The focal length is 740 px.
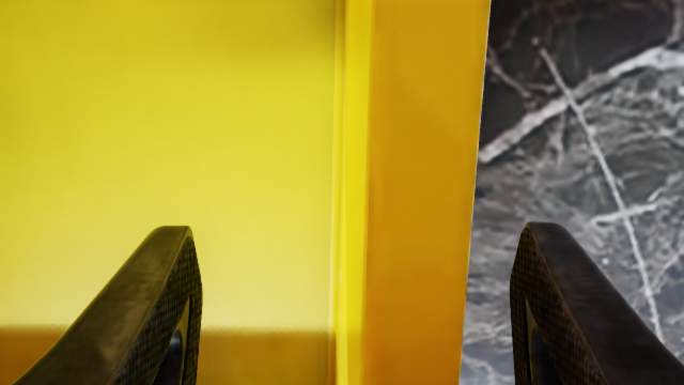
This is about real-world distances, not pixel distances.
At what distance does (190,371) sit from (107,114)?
6.4 cm

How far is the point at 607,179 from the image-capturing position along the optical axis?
0.510ft

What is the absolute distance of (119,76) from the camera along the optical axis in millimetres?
143

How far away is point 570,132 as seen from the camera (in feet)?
0.498

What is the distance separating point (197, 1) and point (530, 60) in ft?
0.217

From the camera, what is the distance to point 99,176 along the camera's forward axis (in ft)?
0.491

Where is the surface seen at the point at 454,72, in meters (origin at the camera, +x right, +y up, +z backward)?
(0.010, 0.011, -0.068)

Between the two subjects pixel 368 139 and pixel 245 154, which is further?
pixel 245 154

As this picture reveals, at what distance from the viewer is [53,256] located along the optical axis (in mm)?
155

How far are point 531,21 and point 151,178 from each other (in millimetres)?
82

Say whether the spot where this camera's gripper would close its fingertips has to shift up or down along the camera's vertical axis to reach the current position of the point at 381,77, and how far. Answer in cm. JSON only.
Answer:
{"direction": "up", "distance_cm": 2.0}

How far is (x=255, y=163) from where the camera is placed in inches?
5.89

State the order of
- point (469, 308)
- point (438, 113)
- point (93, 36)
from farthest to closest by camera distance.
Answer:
point (469, 308)
point (93, 36)
point (438, 113)

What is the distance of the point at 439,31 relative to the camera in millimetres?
66

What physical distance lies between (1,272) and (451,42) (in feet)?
0.410

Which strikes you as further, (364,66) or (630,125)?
(630,125)

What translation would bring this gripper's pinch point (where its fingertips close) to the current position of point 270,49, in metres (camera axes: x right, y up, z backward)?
(-0.014, 0.037, -0.035)

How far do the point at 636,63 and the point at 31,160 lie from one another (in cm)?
12.3

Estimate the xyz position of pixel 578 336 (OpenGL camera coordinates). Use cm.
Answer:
(2.5, -1.5, -7.7)

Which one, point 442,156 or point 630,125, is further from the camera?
point 630,125

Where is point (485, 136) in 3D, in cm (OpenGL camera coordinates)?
(3.0, 1.2, -15.2)

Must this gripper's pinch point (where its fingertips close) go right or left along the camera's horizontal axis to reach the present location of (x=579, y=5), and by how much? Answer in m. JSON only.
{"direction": "right", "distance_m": 0.045}

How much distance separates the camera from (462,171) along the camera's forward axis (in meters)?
0.071

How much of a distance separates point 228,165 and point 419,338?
0.269 feet

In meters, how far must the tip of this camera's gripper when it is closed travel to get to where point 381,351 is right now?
0.031

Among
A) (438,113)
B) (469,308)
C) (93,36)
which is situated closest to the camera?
(438,113)

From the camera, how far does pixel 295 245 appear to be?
0.511 feet
